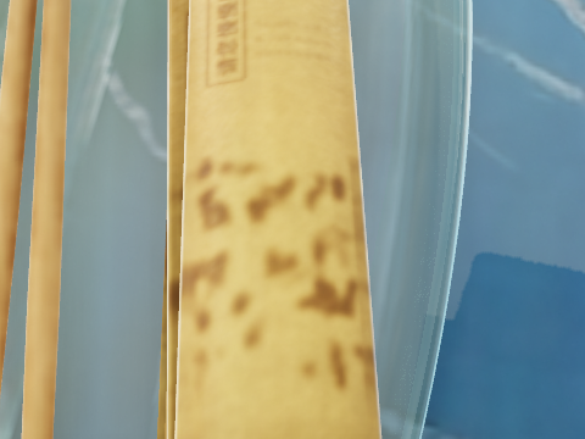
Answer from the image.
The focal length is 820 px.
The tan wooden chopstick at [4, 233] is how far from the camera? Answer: 15.4 centimetres
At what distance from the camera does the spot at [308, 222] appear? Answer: 14.2 centimetres
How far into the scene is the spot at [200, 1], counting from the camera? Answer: 16.7 centimetres
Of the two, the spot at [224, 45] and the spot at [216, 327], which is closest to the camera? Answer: the spot at [216, 327]
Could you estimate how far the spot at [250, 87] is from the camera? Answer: 15.4 centimetres
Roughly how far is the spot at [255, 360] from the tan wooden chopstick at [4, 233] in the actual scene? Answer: 5.7 centimetres
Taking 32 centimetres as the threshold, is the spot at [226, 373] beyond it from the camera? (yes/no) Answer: no
